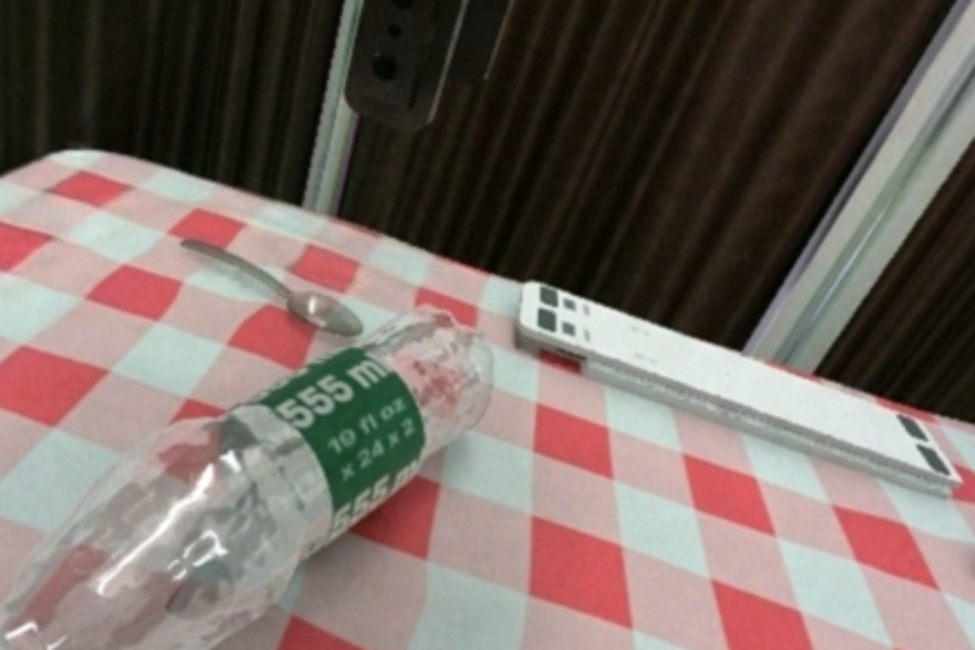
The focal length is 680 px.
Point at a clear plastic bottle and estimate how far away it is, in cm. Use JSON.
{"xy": [124, 552], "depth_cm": 17.4}
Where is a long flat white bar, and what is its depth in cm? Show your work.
Location: (837, 424)
Edges: (517, 314), (956, 472)
Apparent size = sqrt((956 - 517)**2 + (472 - 314)**2) = 467 px
Real size ~ 26.0 cm
Distance = focal length * real size / apparent size = 680 * 26.0 / 467 = 37.9 cm
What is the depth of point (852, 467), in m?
0.38
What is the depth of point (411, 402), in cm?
25.3
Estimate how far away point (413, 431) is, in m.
0.25
